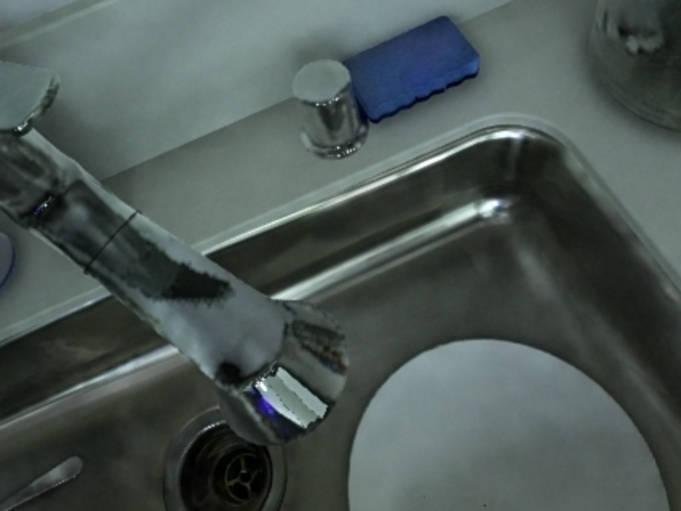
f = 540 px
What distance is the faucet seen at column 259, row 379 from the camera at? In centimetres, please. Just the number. 19.5
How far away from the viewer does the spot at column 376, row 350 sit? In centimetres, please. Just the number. 51.6
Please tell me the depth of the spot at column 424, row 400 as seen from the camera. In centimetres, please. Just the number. 48.2
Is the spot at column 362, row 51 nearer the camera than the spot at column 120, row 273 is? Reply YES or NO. NO
